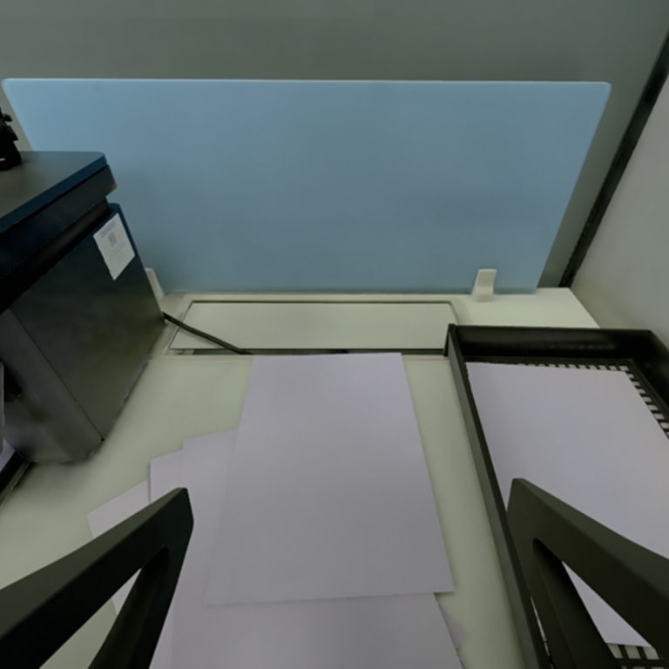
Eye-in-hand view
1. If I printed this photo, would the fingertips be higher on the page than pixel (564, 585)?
yes
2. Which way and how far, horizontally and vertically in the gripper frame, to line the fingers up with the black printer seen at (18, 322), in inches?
left: 11.0 inches, down: 0.8 inches
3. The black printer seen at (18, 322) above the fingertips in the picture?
yes
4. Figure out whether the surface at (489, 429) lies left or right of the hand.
right
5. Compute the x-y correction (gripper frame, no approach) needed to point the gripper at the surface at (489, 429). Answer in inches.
right: 6.5 inches, down: 7.1 inches
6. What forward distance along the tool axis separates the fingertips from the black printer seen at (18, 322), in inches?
approx. 8.6 inches
